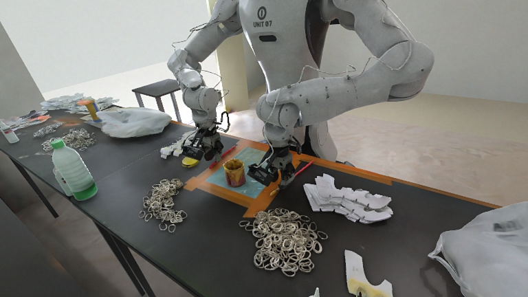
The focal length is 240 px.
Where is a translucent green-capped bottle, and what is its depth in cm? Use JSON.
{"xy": [78, 188], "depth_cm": 75.0}
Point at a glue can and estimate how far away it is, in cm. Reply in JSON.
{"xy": [231, 166], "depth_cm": 81.7}
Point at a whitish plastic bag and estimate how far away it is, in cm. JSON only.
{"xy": [133, 117], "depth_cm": 120.6}
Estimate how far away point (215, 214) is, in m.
0.70
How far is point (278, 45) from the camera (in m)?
0.78
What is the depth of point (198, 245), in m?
0.61
